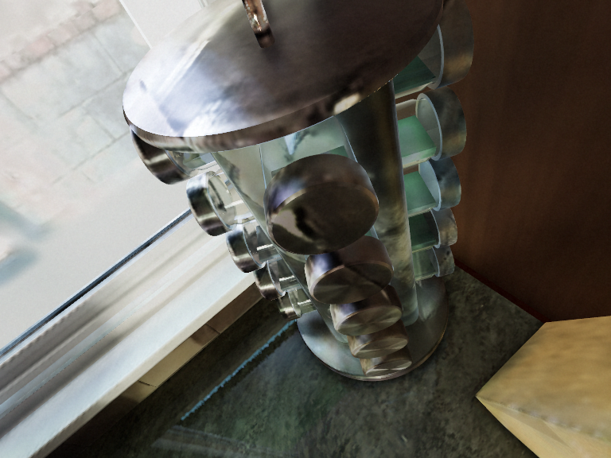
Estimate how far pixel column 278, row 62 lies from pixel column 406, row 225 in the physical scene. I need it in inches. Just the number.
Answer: 5.7
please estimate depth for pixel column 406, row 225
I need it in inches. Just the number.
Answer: 9.4
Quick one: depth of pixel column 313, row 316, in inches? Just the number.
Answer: 16.1
